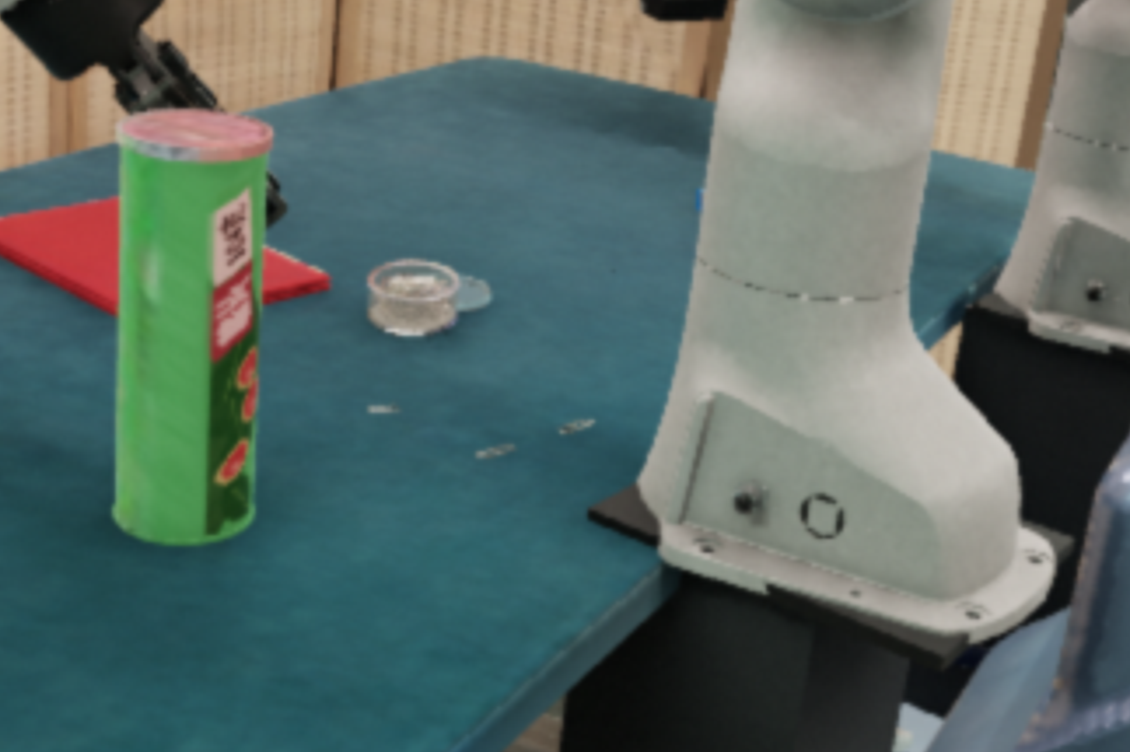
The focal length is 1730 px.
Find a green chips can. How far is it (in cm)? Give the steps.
Position in the image: (211, 403)
Opposite edges: (119, 345), (258, 349)
Span in the image = √((258 - 119)² + (349 - 345)²) = 139 px
True span ≈ 6.4 cm
Depth = focal length × true span / span in the image = 1730 × 6.4 / 139 = 79.7 cm
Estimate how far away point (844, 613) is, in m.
0.829
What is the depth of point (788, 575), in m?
0.853
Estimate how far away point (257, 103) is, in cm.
208.0
